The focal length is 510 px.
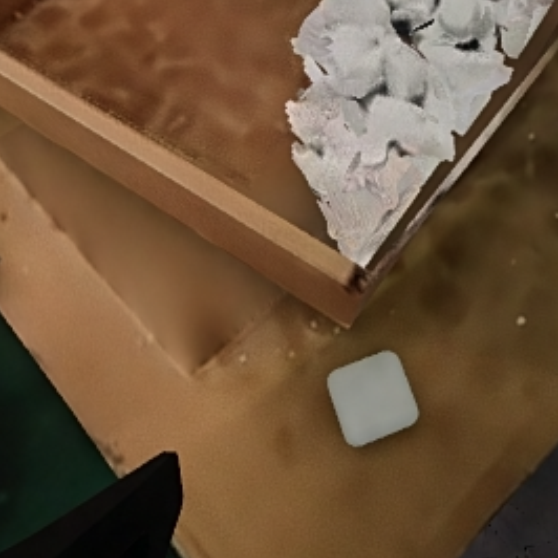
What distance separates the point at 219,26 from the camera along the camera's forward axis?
27.8 cm

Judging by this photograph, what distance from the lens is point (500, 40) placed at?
0.242m

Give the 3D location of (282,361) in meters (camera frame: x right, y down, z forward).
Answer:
(0.007, 0.033, 0.222)

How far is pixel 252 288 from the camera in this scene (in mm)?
234

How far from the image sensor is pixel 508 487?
0.616 ft

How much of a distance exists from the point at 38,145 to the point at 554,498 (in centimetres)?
65.8

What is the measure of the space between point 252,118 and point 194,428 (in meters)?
0.145

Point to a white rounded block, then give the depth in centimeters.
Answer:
[380,389], 19.5 centimeters

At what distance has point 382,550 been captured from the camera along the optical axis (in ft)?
0.633

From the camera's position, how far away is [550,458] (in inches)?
24.09

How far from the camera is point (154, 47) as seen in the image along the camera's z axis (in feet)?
0.925

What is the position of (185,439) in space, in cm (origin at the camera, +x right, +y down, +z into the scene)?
(-3.1, 6.1, 22.2)

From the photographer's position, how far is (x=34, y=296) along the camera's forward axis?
0.254 m
